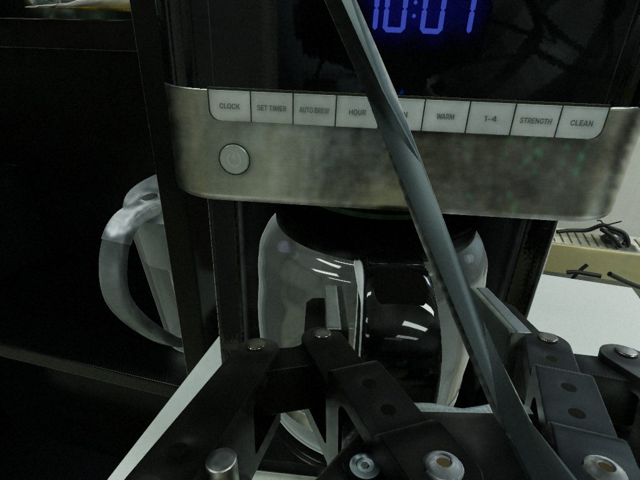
A string stretched from the pitcher at (109, 272) to pixel (392, 453) would measure 0.438 m.
In this photo, of the pitcher at (109, 272) and pixel (454, 423), the more distant one is the pitcher at (109, 272).
Between pixel (353, 235) and pixel (424, 152), the one that comes first in depth is pixel (424, 152).
Depth-wise, pixel (30, 31) exceeds pixel (467, 143) by 0.228 m.
distance from pixel (30, 31) to pixel (424, 152) is roughly 0.416 m
Seen from the camera, pixel (392, 453) lies at a depth of 0.070 m.
In camera coordinates, pixel (193, 112) has a depth of 0.164 m.
In the real scene, pixel (454, 423) and pixel (353, 235) are separated by 0.123 m, point to point.
